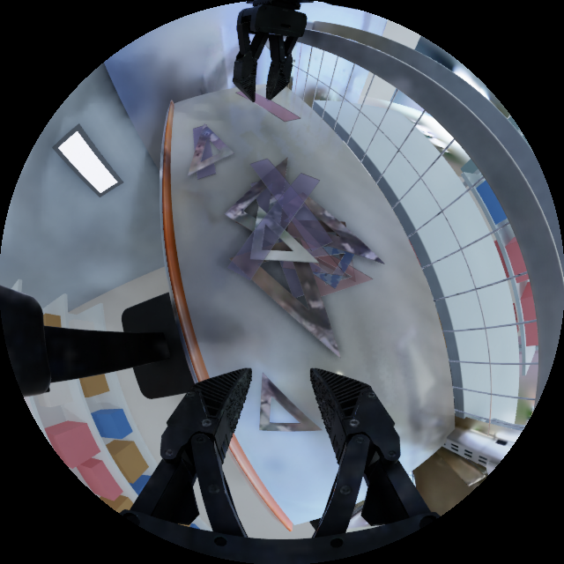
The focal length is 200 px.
<question>If I'm looking through this camera, how far away is the purple straight ruler near 247,254? Round it. Reply in plain English.</question>
<answer>The purple straight ruler near 247,254 sits about 19 centimeters away.</answer>
<question>Can you estimate how far the purple straight ruler near 247,254 is from the pink triangle ruler near 359,279? Round it. Reply in plain English.</question>
<answer>Somewhere around 13 centimeters.</answer>
<question>What's the camera depth reading for the pink triangle ruler near 359,279? Round it. Reply in plain English.</question>
<answer>21 centimeters.</answer>
<question>What is the distance between the camera and the spot at 359,397? Round it. Reply in plain English.</question>
<answer>Approximately 9 centimeters.</answer>
<question>What's the depth of the spot at 248,369 in this frame? Round it. Reply in plain English.</question>
<answer>13 centimeters or so.</answer>
<question>how far away is the spot at 125,266 from the spot at 359,397
Round it. Reply in plain English.</question>
<answer>About 153 centimeters apart.</answer>
